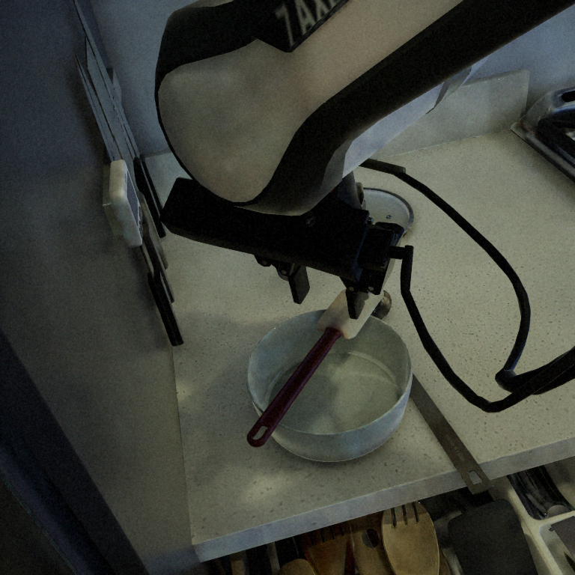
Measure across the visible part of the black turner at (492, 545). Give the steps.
Real size ≈ 7.9 cm
Opposite edges: (457, 558), (524, 534)
Apparent size = sqrt((524 - 457)^2 + (558 - 534)^2) = 71 px
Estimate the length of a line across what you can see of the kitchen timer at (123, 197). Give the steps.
Real size ≈ 8.7 cm
Opposite edges: (111, 162), (139, 245)
Apparent size = sqrt((139 - 111)^2 + (245 - 162)^2) = 88 px
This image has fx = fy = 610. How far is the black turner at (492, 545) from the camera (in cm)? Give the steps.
Distance = focal length * real size / apparent size = 610 * 7.9 / 71 = 67.9 cm
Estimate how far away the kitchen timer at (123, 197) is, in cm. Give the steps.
Distance = focal length * real size / apparent size = 610 * 8.7 / 88 = 60.3 cm
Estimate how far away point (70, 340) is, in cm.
35.2
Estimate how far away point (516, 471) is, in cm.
63.6
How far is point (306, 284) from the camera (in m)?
0.563
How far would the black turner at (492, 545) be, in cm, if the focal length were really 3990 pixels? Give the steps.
Distance = focal length * real size / apparent size = 3990 * 7.9 / 71 = 444.0 cm
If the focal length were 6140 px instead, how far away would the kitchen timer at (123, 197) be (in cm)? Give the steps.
Distance = focal length * real size / apparent size = 6140 * 8.7 / 88 = 607.0 cm
